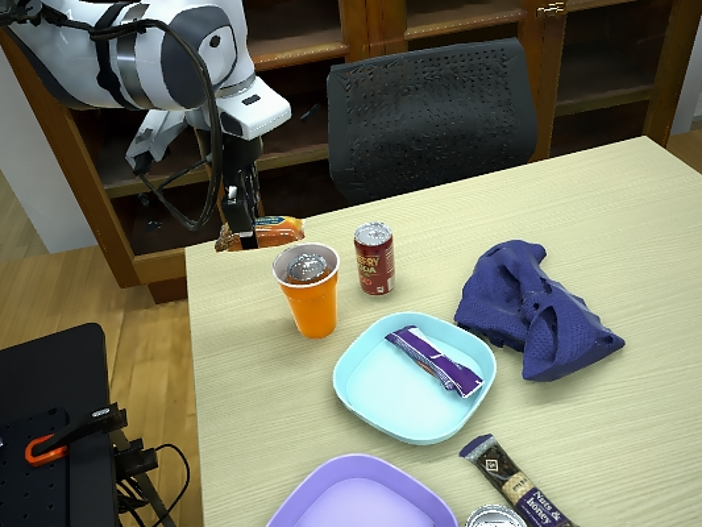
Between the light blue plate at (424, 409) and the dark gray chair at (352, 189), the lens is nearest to the light blue plate.
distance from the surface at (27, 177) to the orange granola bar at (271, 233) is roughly 67.5 inches
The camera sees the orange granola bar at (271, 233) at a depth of 30.8 inches.
